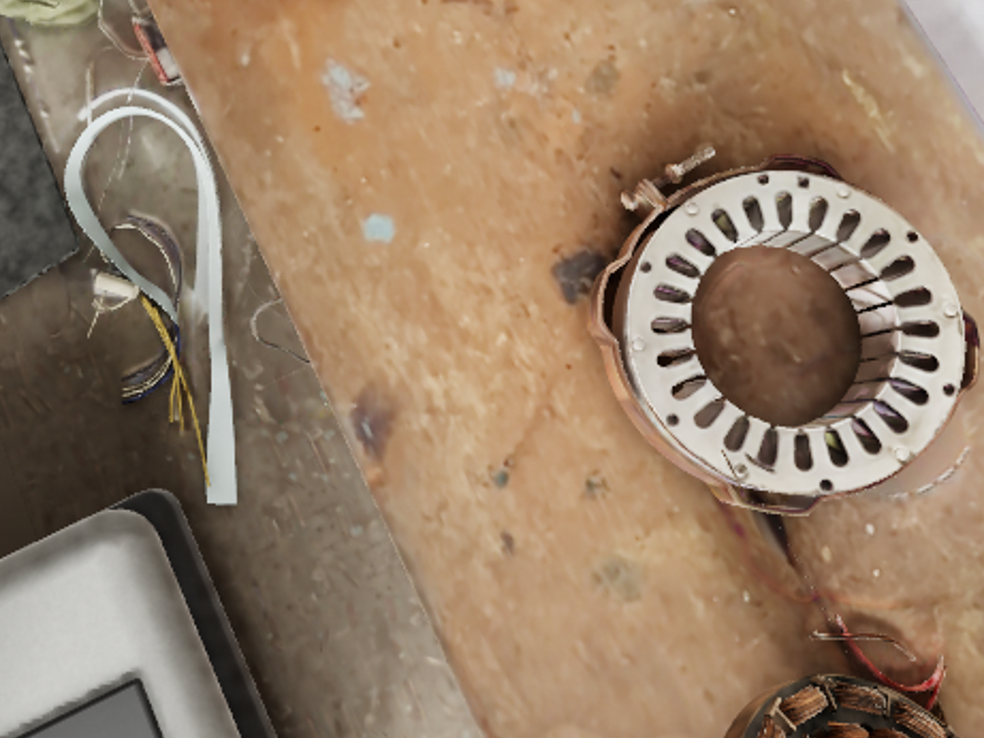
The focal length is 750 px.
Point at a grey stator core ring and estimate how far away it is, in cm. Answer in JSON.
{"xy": [878, 421], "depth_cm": 30.6}
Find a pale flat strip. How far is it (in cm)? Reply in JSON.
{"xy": [223, 431], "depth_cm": 82.1}
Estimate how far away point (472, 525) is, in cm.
32.8
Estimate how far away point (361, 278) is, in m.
0.349
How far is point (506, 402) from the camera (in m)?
0.338
